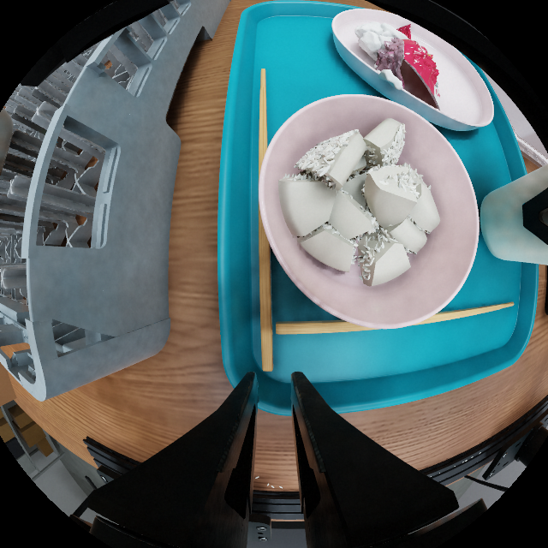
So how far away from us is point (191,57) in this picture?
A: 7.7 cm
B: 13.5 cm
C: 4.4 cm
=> B: 13.5 cm
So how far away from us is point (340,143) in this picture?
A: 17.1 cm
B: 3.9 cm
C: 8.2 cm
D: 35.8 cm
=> C: 8.2 cm
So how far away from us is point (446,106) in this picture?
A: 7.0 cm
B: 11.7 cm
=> B: 11.7 cm
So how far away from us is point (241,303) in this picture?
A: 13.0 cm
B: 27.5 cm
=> A: 13.0 cm
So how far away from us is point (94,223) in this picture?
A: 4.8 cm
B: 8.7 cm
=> B: 8.7 cm
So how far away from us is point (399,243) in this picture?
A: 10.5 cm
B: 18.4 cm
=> A: 10.5 cm
